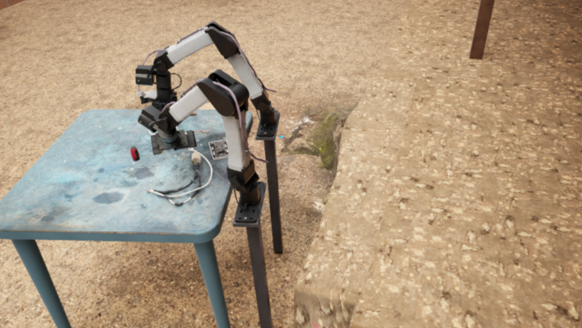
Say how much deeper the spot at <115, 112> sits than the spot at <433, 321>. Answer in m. 0.47 m
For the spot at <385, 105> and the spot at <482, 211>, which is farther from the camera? The spot at <385, 105>
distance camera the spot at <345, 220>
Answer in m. 2.05 m
